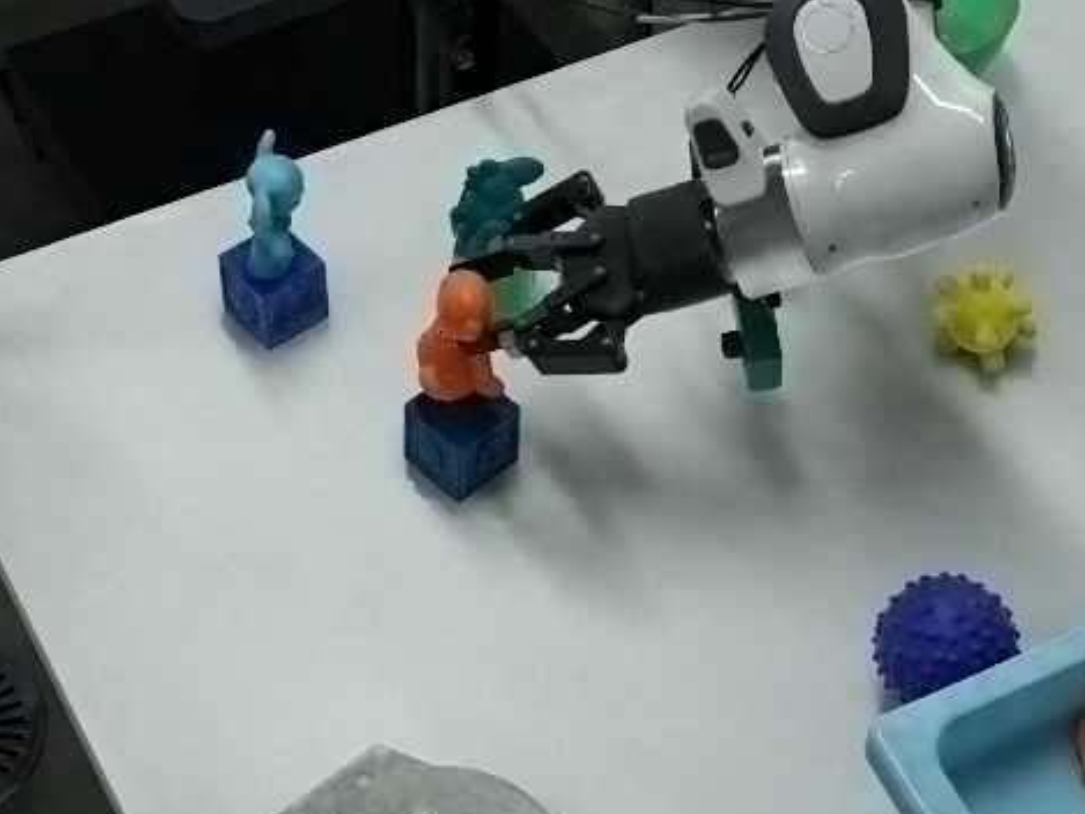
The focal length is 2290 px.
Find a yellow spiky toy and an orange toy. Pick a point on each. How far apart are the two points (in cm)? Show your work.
Yellow spiky toy: at (991, 317), depth ≈ 154.4 cm
Orange toy: at (440, 378), depth ≈ 143.6 cm
Gap in the image plane ≈ 36.8 cm
Depth gap = 154.4 - 143.6 = 10.8 cm
Total distance = √(gap in the image plane² + depth gap²) = √(36.8² + 10.8²) = 38.4 cm
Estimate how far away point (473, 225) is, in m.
1.55
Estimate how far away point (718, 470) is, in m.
1.50
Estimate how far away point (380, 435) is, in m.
1.52
